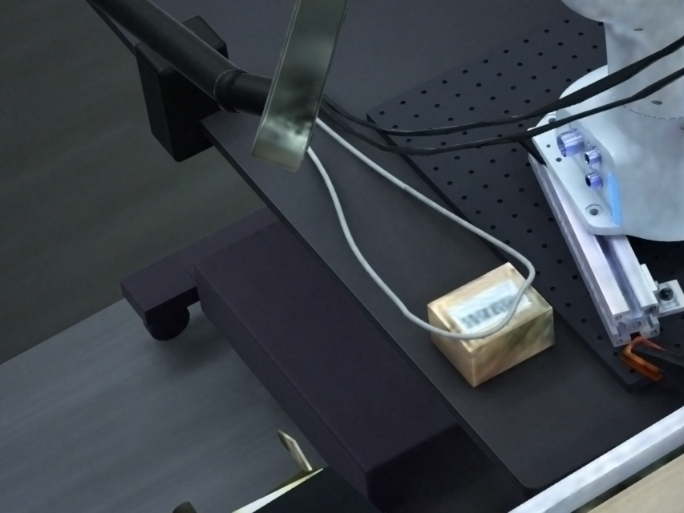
The small carton at <485, 363> or the point at <110, 369>: which one is farther away from the camera?
Answer:
It would be the point at <110, 369>.
Does the camera see the point at <343, 491> from a shorter distance than the point at <380, 239>? Write 1 for yes and 0 for no.
Answer:
1
Is the point at <179, 331> at a shallower depth than the point at <498, 158>? Write 1 for yes and 0 for no.
Answer:
0
nearer the camera? the point at <20, 304> or the point at <479, 246>
Answer:
That's the point at <479, 246>.
How far from the camera would you say the white cable at <366, 266> is?
Answer:
Somewhere near 2.37 meters.
What's the as-the-crow-flies distance from the white cable at <366, 266> to the small carton at <485, 363>?
Answer:
About 0.15 meters apart.
What is the true 3D distance from the point at <479, 246> to the point at <498, 158>?
Answer:
roughly 0.11 meters
